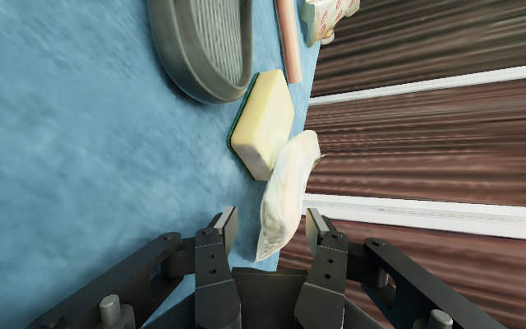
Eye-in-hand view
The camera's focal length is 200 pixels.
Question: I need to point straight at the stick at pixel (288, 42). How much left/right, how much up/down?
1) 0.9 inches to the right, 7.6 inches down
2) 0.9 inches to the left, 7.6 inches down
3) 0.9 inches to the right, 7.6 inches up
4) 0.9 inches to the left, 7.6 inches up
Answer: 3) 0.9 inches to the right, 7.6 inches up

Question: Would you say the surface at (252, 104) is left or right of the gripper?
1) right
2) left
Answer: 2) left

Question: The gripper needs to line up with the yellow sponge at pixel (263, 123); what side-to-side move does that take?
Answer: 0.3 inches to the left

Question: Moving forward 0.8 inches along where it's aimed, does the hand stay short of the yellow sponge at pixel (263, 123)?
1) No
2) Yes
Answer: 2) Yes

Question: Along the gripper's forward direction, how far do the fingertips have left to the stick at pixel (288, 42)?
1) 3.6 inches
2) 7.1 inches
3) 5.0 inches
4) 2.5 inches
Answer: 2) 7.1 inches

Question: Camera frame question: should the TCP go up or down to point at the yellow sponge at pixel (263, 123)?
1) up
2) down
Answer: 1) up

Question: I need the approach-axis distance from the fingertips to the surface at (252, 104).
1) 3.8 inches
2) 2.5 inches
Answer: 2) 2.5 inches

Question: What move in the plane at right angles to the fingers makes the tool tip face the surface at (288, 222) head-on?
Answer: 0.5 inches to the right, 0.3 inches down

